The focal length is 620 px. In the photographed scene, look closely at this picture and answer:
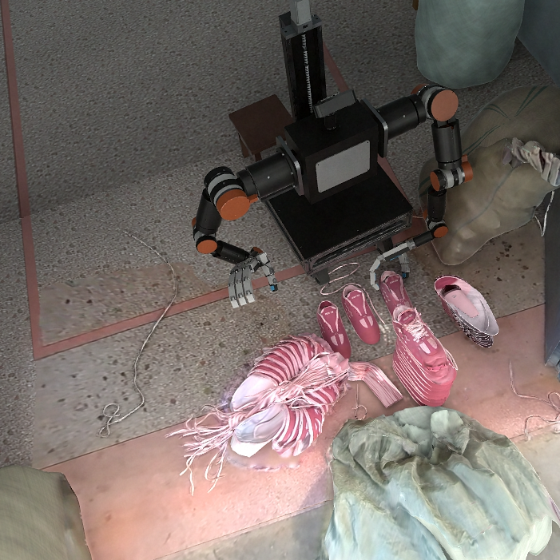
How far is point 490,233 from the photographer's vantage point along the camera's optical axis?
2.644m

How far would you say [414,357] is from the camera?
7.414 ft

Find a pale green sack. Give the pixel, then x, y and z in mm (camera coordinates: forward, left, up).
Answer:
(448,510), at (2100, -575, -785)

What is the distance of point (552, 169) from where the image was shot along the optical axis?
2.372 metres

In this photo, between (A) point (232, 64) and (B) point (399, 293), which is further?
(A) point (232, 64)

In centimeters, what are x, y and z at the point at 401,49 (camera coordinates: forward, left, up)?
(365.3, -71.5, 136.0)

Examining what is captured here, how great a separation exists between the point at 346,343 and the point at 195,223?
2.718ft

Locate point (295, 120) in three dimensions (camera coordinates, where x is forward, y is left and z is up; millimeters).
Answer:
(2472, -60, 639)

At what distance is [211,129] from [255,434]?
1814 mm

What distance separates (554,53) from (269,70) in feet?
5.143

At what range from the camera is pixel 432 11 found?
10.135 ft

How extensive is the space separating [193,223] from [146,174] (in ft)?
3.063

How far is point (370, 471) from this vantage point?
7.629ft

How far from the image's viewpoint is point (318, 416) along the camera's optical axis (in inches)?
96.09

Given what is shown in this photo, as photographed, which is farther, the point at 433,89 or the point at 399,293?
the point at 399,293

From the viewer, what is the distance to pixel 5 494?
221.0cm

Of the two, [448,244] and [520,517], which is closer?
[520,517]

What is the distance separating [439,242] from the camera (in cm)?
283.6
